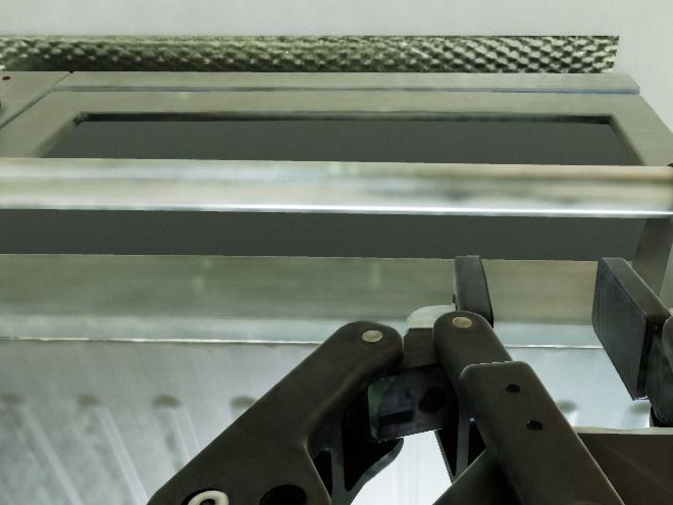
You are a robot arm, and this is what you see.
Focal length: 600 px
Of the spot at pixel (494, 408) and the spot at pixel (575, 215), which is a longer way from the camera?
spot at pixel (575, 215)
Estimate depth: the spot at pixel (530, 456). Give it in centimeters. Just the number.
7.7
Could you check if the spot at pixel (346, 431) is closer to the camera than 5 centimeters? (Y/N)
N
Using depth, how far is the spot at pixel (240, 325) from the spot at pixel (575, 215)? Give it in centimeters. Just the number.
11.2
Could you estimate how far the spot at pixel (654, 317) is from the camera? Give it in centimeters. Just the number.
12.4
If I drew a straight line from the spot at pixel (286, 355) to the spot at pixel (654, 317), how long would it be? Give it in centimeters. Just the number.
12.0
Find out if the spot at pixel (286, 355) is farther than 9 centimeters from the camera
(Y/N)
Y
